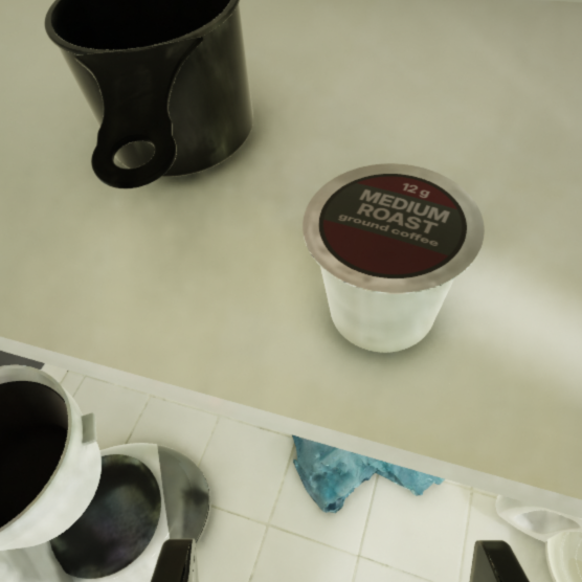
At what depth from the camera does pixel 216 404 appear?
6.67 inches

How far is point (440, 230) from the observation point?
0.137 meters

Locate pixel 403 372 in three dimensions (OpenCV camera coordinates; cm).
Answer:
(3.7, 2.7, 16.3)

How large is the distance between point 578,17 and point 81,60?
26.1 centimetres

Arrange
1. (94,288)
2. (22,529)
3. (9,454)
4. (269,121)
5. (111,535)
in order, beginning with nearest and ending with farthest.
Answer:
1. (94,288)
2. (269,121)
3. (22,529)
4. (9,454)
5. (111,535)

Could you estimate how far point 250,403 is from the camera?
161 millimetres

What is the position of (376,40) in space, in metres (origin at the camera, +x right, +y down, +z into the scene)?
(0.047, -0.139, 0.281)

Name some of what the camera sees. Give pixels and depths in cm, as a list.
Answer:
- small coffee pod (388, 284): 12.8 cm
- black scoop (171, 37): 24.5 cm

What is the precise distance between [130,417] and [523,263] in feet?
2.061

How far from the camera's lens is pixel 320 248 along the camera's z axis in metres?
0.137

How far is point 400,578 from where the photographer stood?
55.3 cm

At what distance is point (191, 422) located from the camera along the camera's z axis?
683 mm

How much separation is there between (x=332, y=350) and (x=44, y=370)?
0.705 meters

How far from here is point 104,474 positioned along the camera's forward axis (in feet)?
1.957

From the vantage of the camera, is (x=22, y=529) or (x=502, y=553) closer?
(x=502, y=553)

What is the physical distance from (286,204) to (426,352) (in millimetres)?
87

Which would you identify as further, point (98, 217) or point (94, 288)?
point (98, 217)

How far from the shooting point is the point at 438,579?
549mm
